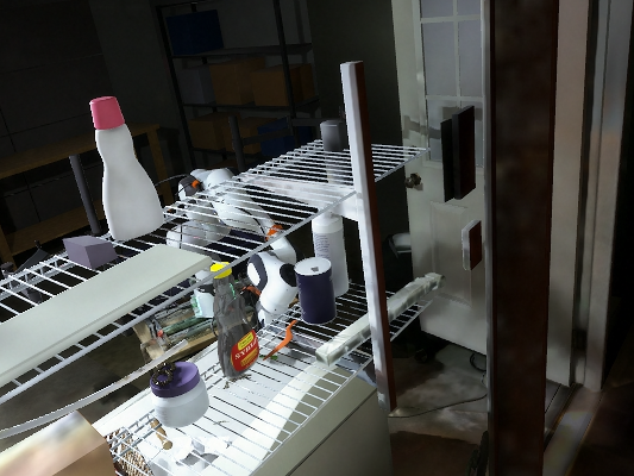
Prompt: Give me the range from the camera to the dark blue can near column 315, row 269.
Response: roughly 4.3 feet

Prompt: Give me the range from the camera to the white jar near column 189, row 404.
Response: roughly 3.5 feet

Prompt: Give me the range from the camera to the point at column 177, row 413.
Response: roughly 3.4 feet

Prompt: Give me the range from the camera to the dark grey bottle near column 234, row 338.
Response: roughly 3.8 feet

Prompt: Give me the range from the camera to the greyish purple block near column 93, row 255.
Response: roughly 2.8 feet

